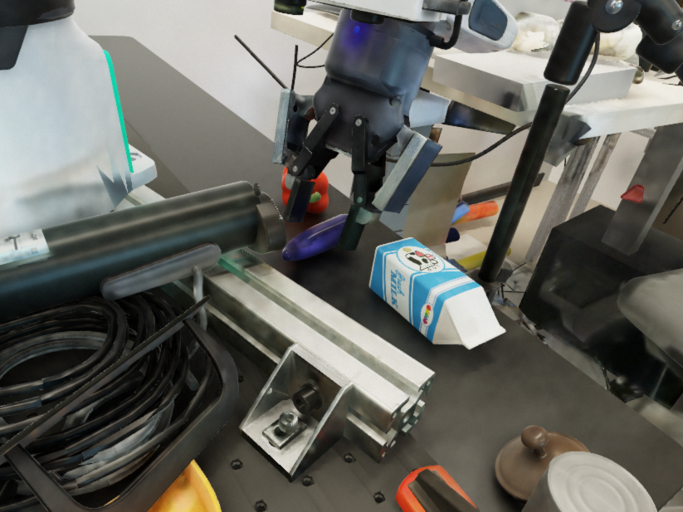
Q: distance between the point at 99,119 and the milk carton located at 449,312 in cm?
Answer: 24.8 cm.
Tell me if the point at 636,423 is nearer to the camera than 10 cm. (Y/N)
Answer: N.
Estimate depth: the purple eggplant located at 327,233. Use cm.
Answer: 42.5 cm.
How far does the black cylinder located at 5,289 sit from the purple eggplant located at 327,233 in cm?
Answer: 24.2 cm.
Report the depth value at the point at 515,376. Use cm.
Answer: 33.5 cm.
